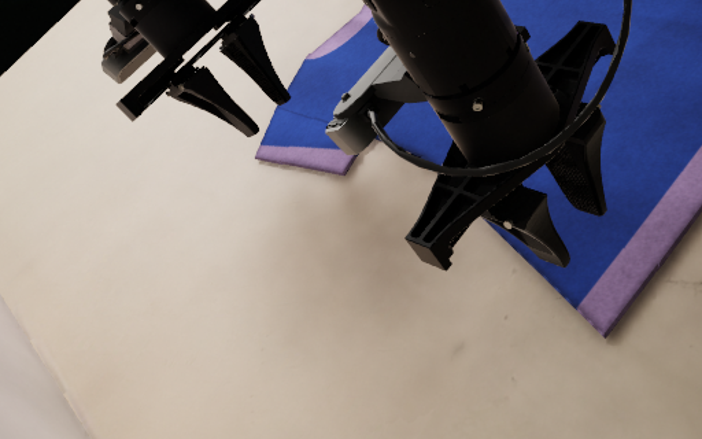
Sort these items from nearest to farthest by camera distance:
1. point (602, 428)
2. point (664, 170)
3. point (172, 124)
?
1. point (602, 428)
2. point (664, 170)
3. point (172, 124)

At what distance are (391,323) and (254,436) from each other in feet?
0.394

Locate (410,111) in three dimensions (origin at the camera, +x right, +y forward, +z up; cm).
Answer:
(4.8, 82.9, 8.7)

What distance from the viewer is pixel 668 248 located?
0.611 metres

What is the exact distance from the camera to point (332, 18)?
0.994 meters

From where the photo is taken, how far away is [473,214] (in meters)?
0.517

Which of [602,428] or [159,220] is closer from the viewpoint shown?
[602,428]

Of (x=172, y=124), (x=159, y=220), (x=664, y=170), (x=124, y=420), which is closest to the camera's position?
(x=664, y=170)

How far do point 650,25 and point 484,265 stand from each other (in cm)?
21.9

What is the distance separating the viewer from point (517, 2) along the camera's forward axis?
83.9cm

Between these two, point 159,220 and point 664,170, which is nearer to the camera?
point 664,170

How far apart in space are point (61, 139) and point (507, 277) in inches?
25.49

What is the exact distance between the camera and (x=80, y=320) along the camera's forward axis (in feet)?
2.997

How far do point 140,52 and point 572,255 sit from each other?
42.6cm

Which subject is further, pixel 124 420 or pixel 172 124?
pixel 172 124

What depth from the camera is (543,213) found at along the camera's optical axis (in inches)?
21.31

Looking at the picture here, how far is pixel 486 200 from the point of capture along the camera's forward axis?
516 millimetres

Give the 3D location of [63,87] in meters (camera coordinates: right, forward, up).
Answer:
(-0.340, 1.230, 0.157)

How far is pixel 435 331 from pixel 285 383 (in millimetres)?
118

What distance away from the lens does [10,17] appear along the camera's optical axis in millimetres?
1945

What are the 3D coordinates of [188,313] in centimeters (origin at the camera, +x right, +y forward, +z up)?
(-12.9, 83.6, -7.4)

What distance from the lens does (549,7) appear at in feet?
2.665

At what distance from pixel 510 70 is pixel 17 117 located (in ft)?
2.941
